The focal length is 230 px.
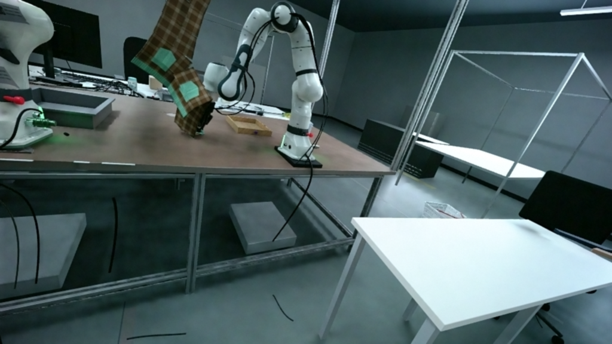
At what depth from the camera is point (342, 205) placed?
2.504 m

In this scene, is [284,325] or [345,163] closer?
[284,325]

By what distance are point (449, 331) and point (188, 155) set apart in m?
1.693

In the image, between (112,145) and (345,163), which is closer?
(112,145)

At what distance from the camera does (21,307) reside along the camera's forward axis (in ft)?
2.726

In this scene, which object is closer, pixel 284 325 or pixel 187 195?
pixel 284 325

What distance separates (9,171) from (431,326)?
4.143 ft

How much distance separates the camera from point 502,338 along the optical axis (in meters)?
0.918

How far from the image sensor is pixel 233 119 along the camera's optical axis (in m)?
1.711

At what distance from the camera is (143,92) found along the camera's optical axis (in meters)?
1.907

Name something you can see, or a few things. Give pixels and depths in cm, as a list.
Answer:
- trousers [167,43]: 96.9 cm
- box [257,128]: 169.3 cm

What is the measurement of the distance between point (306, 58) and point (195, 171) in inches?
27.83

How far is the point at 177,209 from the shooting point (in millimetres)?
1771

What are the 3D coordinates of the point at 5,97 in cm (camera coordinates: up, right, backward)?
(22.0, -88.1, -68.1)

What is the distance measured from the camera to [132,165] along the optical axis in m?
0.790

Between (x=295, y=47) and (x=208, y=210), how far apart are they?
4.529 feet

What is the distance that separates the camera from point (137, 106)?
1.458 m

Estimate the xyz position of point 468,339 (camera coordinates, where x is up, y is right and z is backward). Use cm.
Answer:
(-95.9, 92.8, -133.0)
